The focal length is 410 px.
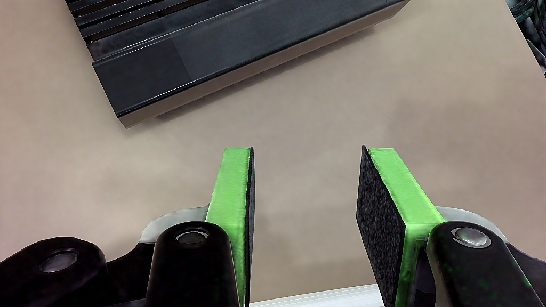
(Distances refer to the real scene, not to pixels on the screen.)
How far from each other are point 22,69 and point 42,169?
60mm

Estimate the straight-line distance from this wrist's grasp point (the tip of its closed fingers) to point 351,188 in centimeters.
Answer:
15.8

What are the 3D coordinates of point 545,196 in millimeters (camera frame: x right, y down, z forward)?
(194, 31, 290)

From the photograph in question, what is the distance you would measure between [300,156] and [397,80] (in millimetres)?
88

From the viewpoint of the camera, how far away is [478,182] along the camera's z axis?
0.281 metres

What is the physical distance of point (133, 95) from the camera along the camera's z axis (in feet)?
0.638

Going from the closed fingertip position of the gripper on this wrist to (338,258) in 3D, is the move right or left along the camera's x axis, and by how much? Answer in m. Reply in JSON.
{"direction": "right", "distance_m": 0.032}

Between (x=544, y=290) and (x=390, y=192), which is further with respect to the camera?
(x=390, y=192)

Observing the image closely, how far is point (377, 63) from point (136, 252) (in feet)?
0.796

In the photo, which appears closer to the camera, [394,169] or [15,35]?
[394,169]

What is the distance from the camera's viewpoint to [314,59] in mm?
270

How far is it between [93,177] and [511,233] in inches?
10.81

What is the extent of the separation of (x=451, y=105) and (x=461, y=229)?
24.4cm

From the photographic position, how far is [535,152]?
29.3 cm

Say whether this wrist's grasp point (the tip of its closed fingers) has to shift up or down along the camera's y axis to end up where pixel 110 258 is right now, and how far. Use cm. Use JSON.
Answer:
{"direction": "down", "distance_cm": 5.1}

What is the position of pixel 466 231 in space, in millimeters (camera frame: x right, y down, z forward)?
(31, 12, 65)

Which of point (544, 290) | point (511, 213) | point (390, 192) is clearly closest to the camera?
point (544, 290)

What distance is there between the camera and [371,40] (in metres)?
0.280

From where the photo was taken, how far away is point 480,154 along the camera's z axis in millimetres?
284

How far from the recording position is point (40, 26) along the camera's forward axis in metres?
0.240

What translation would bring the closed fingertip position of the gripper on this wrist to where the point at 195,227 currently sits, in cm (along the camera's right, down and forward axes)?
(-2.2, 0.4, -4.3)

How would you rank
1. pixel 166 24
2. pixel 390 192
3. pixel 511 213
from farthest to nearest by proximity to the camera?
1. pixel 511 213
2. pixel 166 24
3. pixel 390 192

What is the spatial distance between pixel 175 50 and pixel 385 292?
0.520ft

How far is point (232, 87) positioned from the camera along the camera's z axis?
25.7cm

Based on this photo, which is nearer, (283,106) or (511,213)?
(283,106)

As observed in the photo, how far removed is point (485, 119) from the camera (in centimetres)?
28.9

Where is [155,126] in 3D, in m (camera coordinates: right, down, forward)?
(-0.071, -0.017, 0.245)
